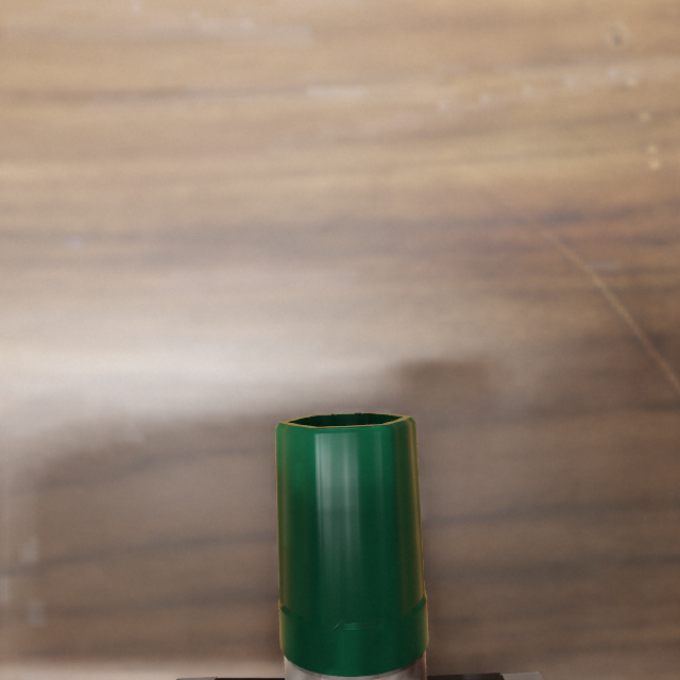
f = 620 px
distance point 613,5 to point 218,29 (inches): 2.8
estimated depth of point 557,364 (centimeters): 11.0
